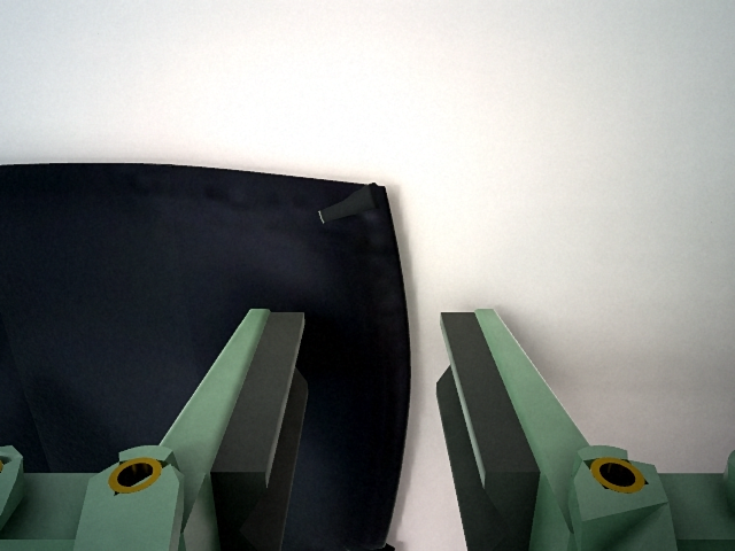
Operator: Okay, the point at [401, 289] versus the point at [519, 535]: which one's closer to the camera? Answer in JSON.
Robot: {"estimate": "point at [519, 535]"}
Operator: What is the depth value of the point at [267, 450] (millimetres)? Answer in JSON.
Robot: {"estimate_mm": 78}
Operator: Estimate the extra distance from the camera to the point at [280, 232] compared with the point at [48, 518]. [millimetres] Answer in JSON.
Robot: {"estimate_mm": 59}
Operator: Along the optical axis, what's the offset from the point at [154, 281] to the point at [87, 455] (millimetres)? Answer in JSON.
Robot: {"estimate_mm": 29}
Operator: What distance separates the point at [280, 232] from the point at [154, 281] (millimetres)? Answer in JSON.
Robot: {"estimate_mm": 40}
